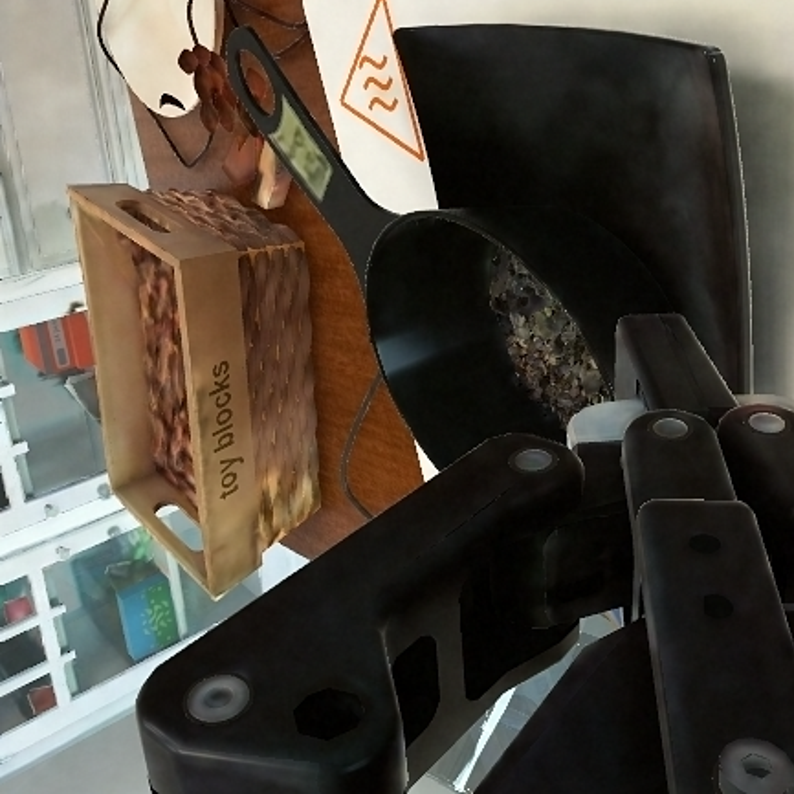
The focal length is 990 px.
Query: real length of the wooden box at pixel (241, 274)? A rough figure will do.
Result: 33 centimetres
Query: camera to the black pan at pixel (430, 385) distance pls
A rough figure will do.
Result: 28 centimetres
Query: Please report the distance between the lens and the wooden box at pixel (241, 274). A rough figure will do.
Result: 74 centimetres
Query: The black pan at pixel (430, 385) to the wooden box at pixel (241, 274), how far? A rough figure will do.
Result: 49 centimetres
